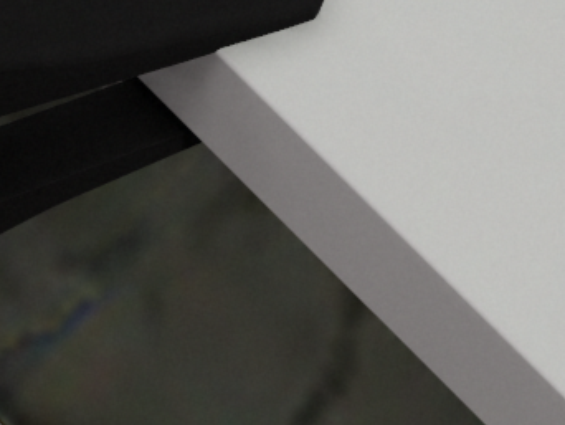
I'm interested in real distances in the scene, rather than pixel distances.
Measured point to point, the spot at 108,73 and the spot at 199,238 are 0.15 m apart.
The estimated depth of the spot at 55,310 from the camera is 0.51 m.
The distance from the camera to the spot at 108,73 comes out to 0.37 m.
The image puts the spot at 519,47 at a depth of 0.39 m.
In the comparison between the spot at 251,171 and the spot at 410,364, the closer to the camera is the spot at 251,171.
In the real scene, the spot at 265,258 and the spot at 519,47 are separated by 0.13 m, point to point.
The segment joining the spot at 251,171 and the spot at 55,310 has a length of 0.13 m.
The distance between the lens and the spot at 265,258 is 0.52 m.
